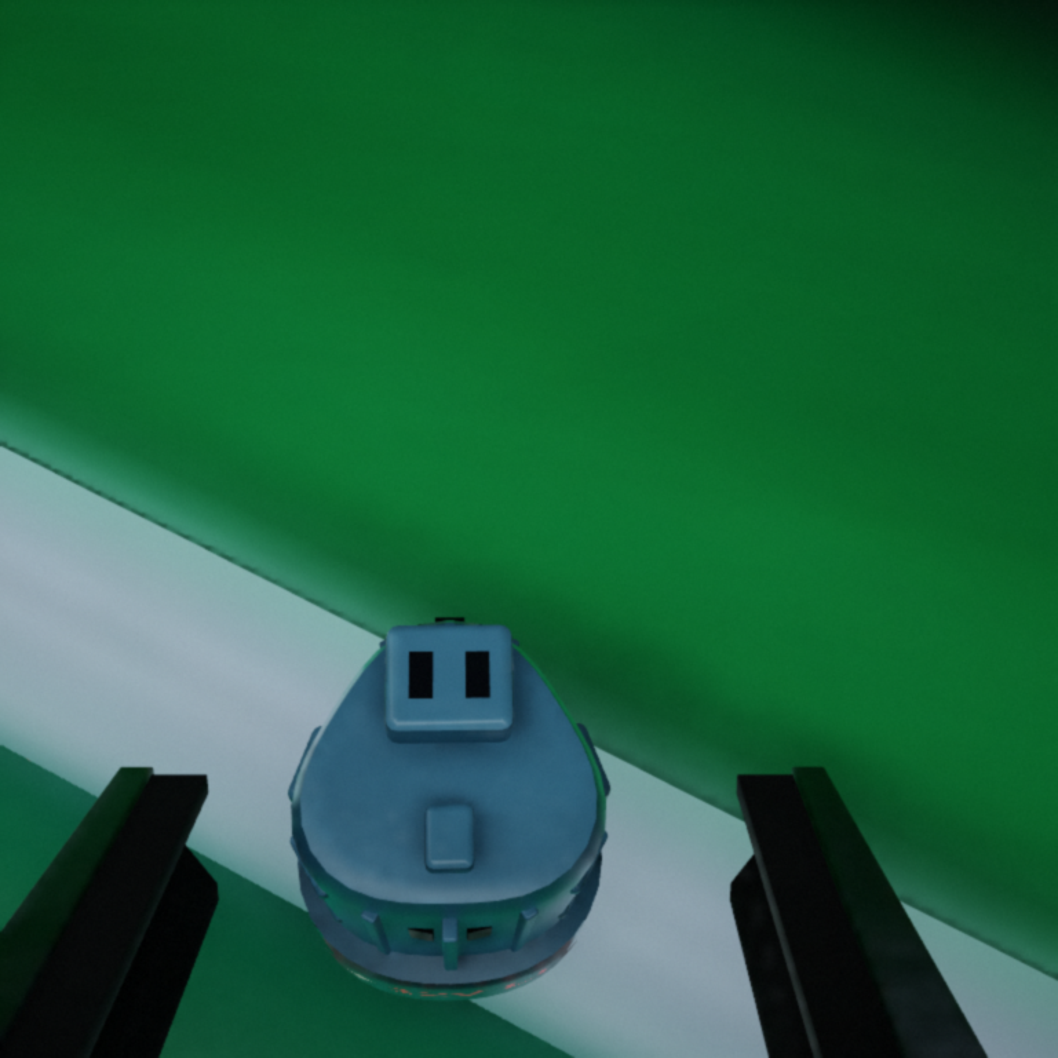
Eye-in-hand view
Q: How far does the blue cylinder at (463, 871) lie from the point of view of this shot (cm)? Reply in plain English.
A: Estimated at 14.3 cm.
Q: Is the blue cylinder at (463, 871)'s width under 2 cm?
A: no
